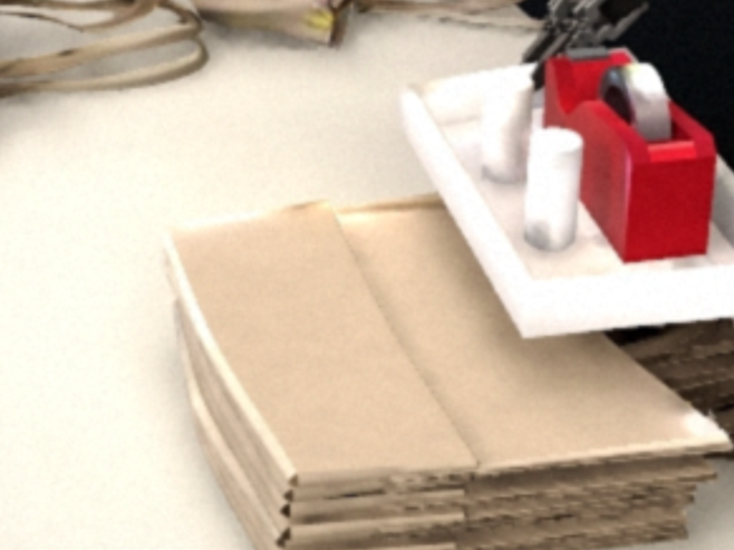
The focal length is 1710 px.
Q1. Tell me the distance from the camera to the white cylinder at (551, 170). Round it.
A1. Approx. 113 centimeters

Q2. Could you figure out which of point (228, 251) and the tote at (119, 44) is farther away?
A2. The tote at (119, 44)

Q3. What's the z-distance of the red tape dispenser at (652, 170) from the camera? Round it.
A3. Approx. 112 centimeters

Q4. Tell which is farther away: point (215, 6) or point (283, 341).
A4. Point (215, 6)

